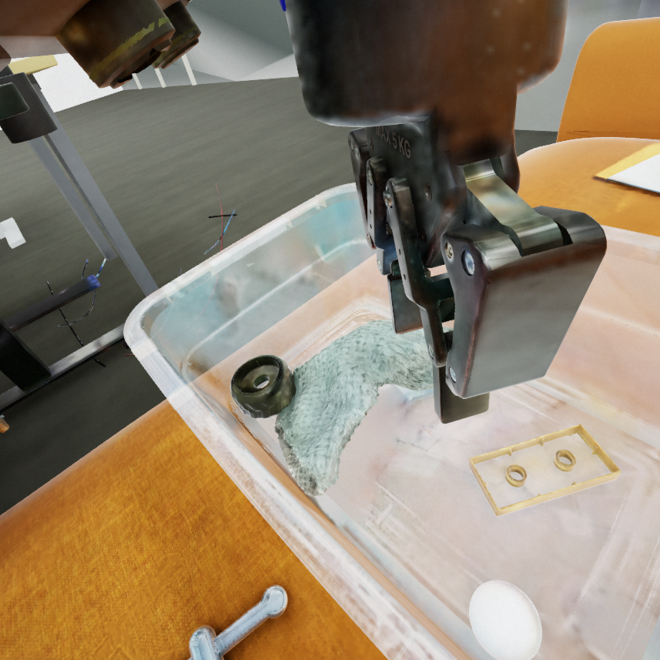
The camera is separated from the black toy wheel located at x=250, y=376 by 375 mm.
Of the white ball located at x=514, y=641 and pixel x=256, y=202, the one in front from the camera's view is the white ball located at x=514, y=641.
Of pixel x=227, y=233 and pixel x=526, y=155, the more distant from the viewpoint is pixel x=227, y=233.
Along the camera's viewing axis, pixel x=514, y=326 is 97 mm out.
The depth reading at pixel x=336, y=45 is 91 mm.
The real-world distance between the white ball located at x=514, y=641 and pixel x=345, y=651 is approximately 100 mm.
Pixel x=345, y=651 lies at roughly 241 mm from the camera.
